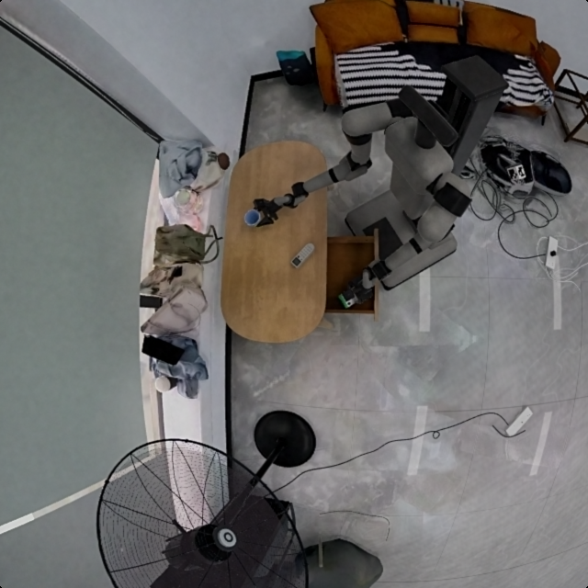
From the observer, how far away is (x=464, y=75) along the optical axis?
0.403 metres

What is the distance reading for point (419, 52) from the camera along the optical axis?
1232mm

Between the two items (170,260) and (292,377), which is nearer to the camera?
(170,260)

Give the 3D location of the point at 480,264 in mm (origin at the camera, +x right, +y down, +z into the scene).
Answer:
(1117, -178, 1449)

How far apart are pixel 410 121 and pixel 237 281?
1005mm

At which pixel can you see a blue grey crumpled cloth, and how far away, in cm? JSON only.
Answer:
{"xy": [174, 165], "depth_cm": 129.1}

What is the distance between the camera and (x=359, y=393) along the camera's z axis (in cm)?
157.9

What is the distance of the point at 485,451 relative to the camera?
132.8cm

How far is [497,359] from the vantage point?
1.376m

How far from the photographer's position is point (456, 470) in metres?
1.365

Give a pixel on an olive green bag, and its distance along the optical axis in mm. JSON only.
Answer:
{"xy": [190, 242], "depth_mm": 1349}

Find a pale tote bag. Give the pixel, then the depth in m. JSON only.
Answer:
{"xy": [187, 308], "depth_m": 1.327}

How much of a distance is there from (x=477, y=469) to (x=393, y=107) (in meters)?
2.001

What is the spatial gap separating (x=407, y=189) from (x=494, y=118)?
1.566 m

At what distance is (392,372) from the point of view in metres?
1.541

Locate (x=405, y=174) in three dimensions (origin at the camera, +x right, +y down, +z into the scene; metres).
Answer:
(0.311, -0.334, 0.707)

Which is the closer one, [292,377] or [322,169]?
[322,169]

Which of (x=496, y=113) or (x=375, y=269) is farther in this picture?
(x=496, y=113)

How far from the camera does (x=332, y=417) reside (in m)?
1.607

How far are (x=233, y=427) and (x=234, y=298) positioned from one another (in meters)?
0.991
